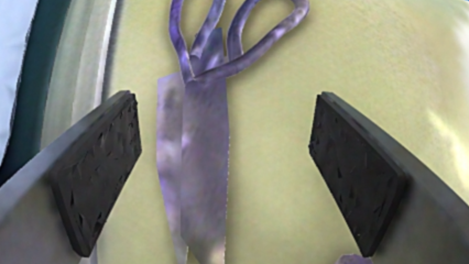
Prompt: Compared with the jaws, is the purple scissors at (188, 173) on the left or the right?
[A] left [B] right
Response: [A] left

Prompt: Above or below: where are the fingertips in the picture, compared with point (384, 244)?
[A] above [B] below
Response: [A] above

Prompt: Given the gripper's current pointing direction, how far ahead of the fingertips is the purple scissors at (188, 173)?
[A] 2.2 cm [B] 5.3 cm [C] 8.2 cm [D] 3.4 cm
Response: [D] 3.4 cm

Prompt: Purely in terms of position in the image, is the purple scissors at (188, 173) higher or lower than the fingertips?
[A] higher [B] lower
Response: [B] lower

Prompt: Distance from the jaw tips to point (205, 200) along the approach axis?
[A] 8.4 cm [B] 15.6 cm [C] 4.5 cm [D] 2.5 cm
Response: [D] 2.5 cm

